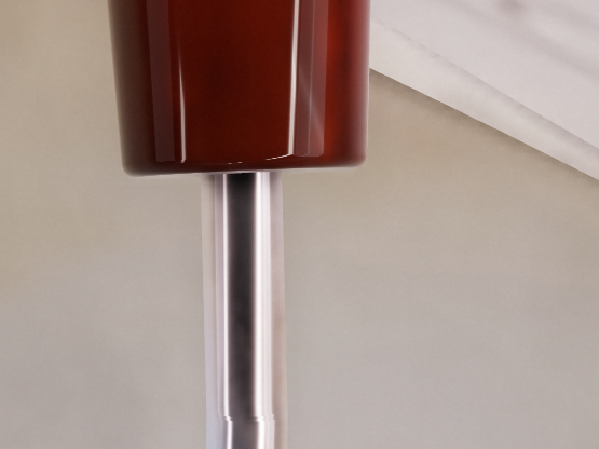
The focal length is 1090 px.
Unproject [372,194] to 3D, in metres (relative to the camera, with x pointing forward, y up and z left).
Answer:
(0.204, 0.006, -0.013)

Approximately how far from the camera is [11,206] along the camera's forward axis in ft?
0.65

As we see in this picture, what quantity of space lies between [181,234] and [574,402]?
78 mm

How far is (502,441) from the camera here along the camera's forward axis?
0.664 ft

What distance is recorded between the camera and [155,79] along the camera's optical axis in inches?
4.55

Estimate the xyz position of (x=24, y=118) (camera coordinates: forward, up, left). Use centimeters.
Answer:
(19.9, 2.0, 5.1)

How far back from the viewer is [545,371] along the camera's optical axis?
0.20 m

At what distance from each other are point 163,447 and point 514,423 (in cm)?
6.4

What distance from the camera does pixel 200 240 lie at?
0.658 ft

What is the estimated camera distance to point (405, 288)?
20.3cm

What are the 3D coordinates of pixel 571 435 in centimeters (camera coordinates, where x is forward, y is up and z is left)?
(20.4, -3.8, -4.9)

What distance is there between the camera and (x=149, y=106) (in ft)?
0.38

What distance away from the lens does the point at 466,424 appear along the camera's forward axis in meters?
0.20

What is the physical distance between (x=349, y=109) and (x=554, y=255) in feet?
0.32

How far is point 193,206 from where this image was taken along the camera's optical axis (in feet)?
0.66
